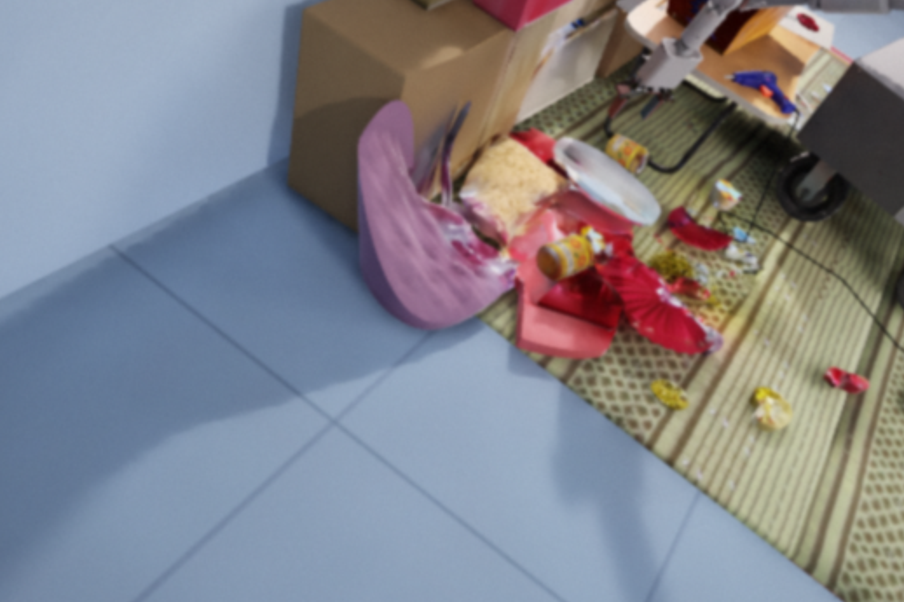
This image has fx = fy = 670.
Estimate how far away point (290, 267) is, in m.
1.069
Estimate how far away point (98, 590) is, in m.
0.725
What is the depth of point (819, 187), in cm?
158.9
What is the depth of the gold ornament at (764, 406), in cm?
115.7
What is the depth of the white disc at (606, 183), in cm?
145.3
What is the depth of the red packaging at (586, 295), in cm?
121.7
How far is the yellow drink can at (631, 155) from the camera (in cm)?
152.3
